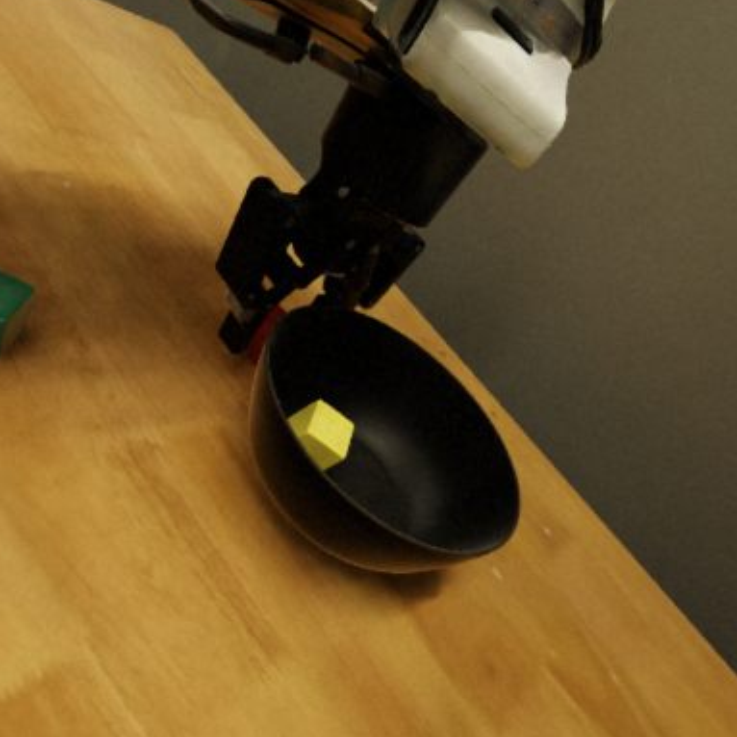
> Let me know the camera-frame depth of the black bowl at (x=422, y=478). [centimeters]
36.5
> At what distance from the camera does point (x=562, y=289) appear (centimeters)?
56.9
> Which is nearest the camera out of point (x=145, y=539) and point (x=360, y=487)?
point (x=145, y=539)
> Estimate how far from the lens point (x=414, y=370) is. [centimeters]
37.9
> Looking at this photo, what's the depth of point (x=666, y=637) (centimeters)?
44.1
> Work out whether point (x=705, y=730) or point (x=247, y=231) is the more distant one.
point (x=705, y=730)
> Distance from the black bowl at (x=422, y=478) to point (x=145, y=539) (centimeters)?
19.7
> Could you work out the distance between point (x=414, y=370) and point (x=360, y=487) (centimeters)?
9.2
